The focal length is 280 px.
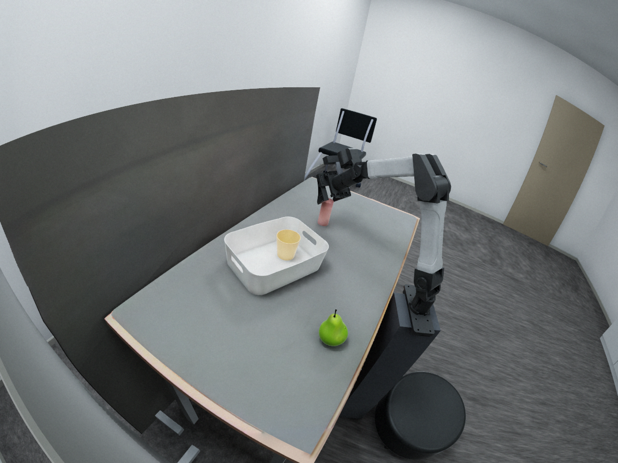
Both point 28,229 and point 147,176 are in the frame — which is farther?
point 147,176

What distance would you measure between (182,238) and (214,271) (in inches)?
6.03

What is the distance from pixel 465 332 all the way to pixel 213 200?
1892 mm

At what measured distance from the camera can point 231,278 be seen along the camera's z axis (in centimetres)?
80.3

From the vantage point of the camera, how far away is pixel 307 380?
579mm

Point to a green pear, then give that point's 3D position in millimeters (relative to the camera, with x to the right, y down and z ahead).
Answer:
(328, 331), at (45, 235, 640)

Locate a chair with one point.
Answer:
(310, 169)

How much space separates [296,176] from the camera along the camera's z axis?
1.436 metres

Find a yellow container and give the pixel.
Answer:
(286, 246)

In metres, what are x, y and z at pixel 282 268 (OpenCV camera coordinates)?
(-0.083, 0.115, 0.875)

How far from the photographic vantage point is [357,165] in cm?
86.0

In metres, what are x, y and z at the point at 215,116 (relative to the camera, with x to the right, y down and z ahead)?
(-0.274, -0.338, 0.755)

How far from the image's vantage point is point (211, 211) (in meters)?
0.919

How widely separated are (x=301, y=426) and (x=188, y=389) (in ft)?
0.818

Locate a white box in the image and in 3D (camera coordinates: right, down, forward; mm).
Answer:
(243, 244), at (-209, 41, 890)

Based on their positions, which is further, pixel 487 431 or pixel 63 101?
pixel 487 431

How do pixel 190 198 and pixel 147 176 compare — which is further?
pixel 190 198

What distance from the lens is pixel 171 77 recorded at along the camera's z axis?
1273 mm

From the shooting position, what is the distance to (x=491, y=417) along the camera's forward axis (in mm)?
1196

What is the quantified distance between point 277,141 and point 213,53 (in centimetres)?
90.6

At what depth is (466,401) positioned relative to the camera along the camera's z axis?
129.5cm
